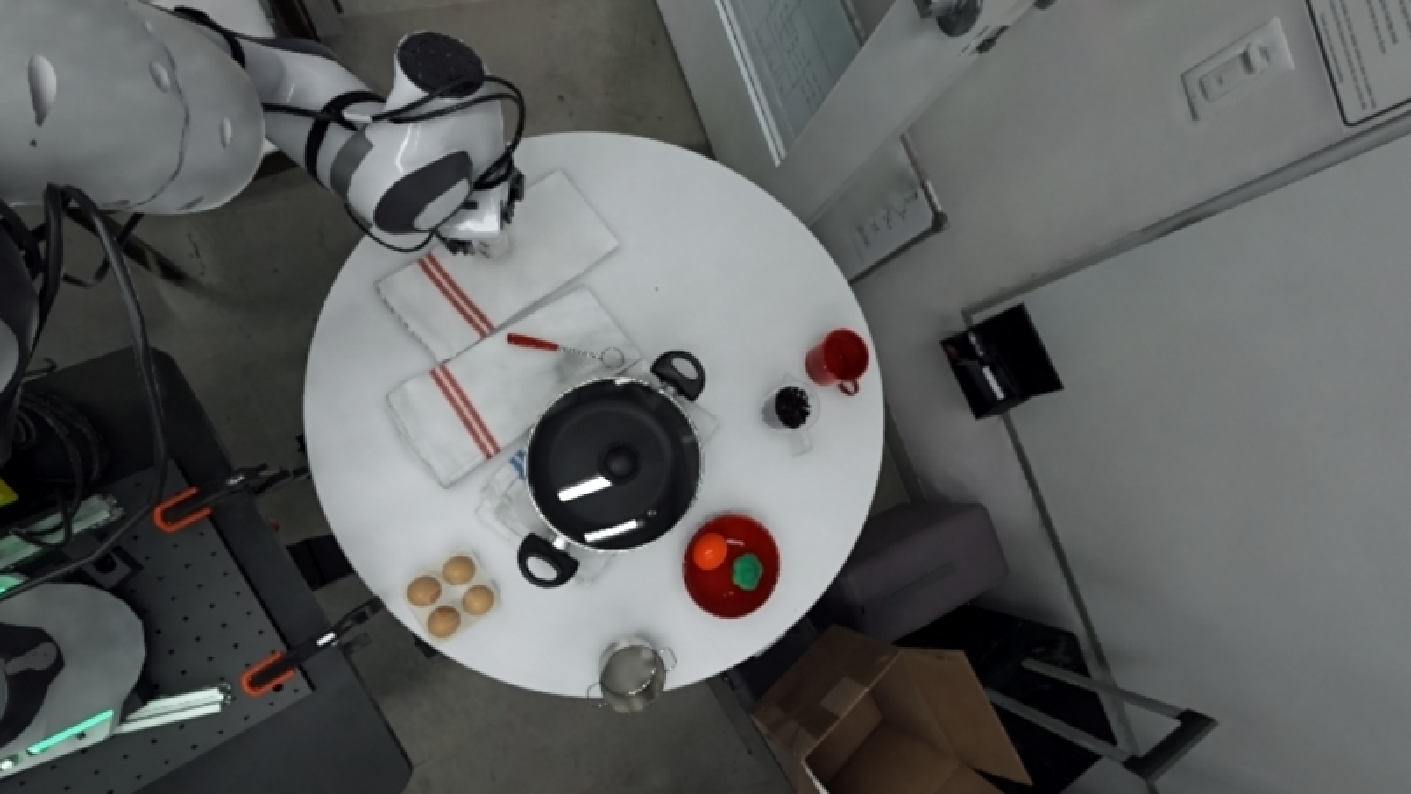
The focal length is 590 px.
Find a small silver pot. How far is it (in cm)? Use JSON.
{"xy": [637, 687], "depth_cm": 90.0}
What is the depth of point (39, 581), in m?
0.288
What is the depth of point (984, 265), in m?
1.287
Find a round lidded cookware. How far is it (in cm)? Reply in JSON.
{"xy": [626, 472], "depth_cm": 77.1}
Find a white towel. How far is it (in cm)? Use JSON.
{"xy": [479, 393], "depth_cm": 86.3}
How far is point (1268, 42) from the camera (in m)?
0.751
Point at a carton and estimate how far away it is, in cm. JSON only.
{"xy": [886, 719], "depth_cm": 123.8}
